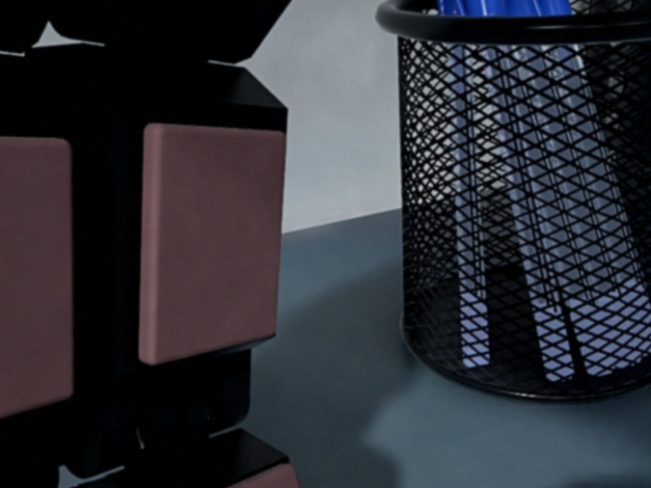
Length of the straight line joining the round black mesh pen holder at (x=515, y=332) and the point at (x=243, y=82) (metres)? -> Just about 0.120 metres.
When you look at this photo, can you tell me which of the two, the round black mesh pen holder at (x=515, y=332) or the point at (x=242, y=224), is positioned farther away from the camera that took it? -> The round black mesh pen holder at (x=515, y=332), it's more distant.
Where along the depth axis is the point at (x=8, y=66), counting from the camera (metres)? -> Close to 0.084 metres.
does the camera sit more than 0.04 metres from the point at (x=92, y=463)
Return a boolean. -> true
Camera distance of the point at (x=26, y=170) (metres)? -> 0.077 metres.
